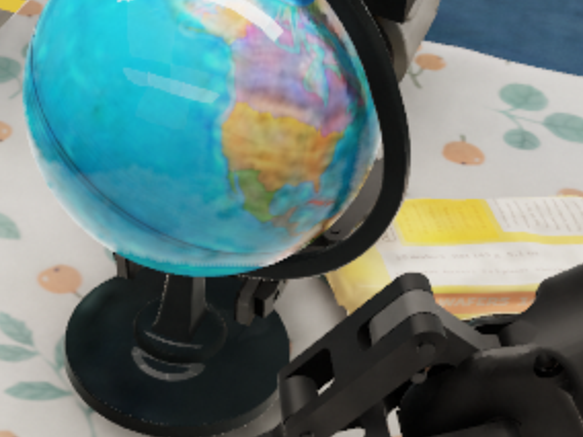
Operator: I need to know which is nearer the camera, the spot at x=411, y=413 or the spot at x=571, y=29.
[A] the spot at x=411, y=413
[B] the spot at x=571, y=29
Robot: [A]
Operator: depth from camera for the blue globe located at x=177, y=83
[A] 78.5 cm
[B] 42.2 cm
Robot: [B]
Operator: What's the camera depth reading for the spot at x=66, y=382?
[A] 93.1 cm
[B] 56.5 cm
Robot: [B]
